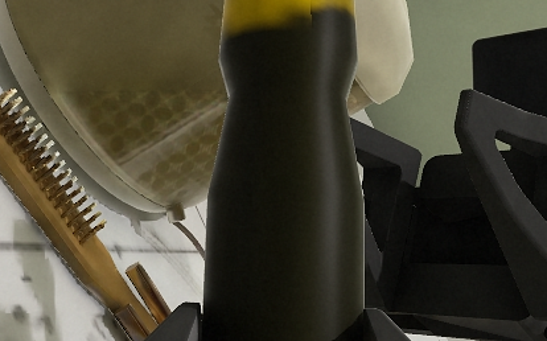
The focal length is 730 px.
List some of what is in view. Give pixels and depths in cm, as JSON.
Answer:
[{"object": "wooden wire brush", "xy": [66, 220], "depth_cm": 51.1}, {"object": "brown handled pliers", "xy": [134, 274], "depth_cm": 53.9}]

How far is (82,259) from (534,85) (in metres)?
0.324

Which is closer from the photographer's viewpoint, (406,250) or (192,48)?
(406,250)

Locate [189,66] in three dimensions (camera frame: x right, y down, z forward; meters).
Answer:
(-0.060, -0.074, 0.518)

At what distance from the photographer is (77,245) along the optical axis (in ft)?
1.660

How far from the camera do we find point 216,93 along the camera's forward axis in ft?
1.737

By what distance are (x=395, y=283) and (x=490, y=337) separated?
0.039 m

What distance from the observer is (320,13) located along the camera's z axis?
0.379 ft

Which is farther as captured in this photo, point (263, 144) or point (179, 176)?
point (179, 176)

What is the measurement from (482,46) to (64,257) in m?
0.317

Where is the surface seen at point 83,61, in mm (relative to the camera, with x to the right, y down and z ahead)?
(-137, -79, 522)

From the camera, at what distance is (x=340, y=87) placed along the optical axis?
118mm

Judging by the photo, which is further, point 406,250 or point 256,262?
point 406,250

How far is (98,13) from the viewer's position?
1.691 ft

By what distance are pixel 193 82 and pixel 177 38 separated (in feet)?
0.109

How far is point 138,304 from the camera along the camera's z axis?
1.773ft

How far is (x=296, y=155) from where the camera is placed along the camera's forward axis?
110 mm

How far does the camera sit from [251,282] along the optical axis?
106 mm
